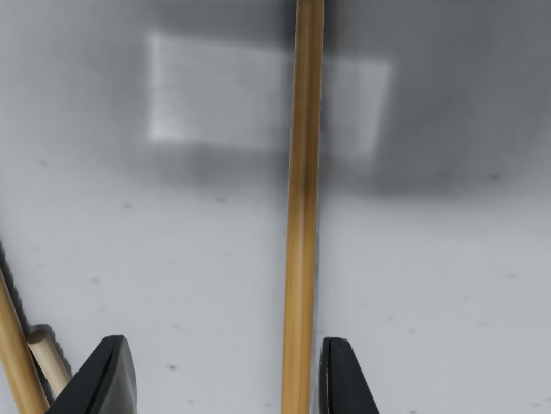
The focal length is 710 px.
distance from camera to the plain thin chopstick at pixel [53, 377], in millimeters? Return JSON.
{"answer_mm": 166}
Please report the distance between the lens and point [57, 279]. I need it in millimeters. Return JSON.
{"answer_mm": 155}
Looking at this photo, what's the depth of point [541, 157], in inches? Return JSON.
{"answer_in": 5.0}
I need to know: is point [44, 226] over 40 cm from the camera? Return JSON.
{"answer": false}
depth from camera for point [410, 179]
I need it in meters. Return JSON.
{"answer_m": 0.132}
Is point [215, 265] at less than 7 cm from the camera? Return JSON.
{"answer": false}
